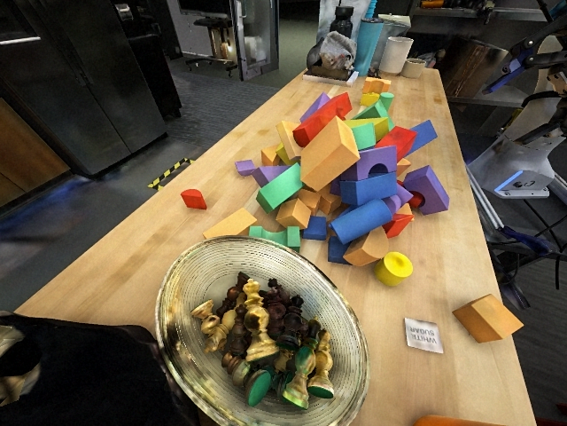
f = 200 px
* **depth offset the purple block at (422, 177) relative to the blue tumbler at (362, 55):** -0.49m
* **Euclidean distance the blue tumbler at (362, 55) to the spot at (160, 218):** 0.97m
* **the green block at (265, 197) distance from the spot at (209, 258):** 0.11m
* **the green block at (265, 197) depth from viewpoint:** 0.29m
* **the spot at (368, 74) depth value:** 0.89m
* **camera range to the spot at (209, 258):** 0.27m
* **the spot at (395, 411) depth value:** 0.20m
